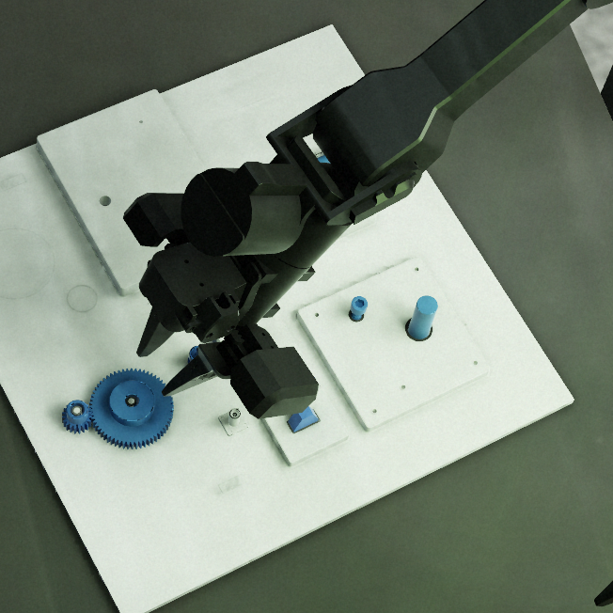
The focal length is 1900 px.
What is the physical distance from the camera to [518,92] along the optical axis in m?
1.59

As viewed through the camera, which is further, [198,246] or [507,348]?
[507,348]

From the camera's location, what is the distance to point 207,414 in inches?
56.00

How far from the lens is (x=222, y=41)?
1582mm

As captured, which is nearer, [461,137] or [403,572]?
[403,572]

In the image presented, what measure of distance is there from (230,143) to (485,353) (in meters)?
0.27

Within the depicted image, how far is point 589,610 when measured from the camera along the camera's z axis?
138.8 centimetres

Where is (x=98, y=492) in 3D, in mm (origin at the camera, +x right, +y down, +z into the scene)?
(-152, 136, 1386)

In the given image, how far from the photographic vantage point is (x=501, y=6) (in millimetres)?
1226

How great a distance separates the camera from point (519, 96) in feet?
5.20

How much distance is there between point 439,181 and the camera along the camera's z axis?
5.054 ft

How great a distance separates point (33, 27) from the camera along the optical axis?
1570 mm

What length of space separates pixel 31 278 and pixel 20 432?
126 millimetres

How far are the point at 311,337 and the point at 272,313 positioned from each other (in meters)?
0.10

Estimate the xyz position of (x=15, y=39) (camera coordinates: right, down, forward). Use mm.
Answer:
(-239, -219, 1563)

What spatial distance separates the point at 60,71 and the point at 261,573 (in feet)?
1.50

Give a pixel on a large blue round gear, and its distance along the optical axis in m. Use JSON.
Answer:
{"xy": [127, 421], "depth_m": 1.394}
